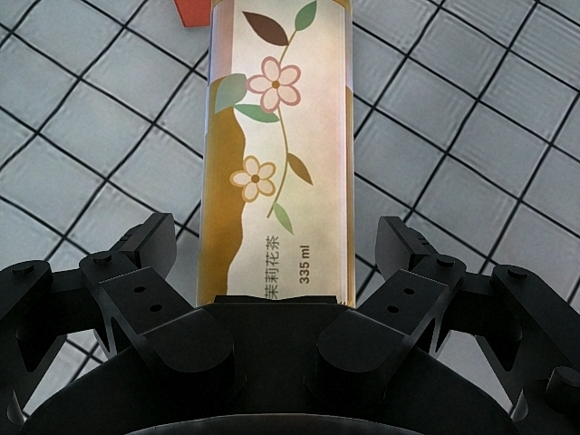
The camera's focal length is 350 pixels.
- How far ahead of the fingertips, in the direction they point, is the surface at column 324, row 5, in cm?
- 1.5cm
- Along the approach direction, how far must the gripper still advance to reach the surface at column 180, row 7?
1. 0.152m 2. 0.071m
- 2.
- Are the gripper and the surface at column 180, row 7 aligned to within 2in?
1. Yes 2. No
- 2.
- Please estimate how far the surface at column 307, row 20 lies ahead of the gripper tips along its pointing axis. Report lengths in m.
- 0.011m
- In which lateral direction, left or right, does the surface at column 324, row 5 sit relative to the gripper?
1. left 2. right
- 2.
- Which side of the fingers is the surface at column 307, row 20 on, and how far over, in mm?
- right by 13mm
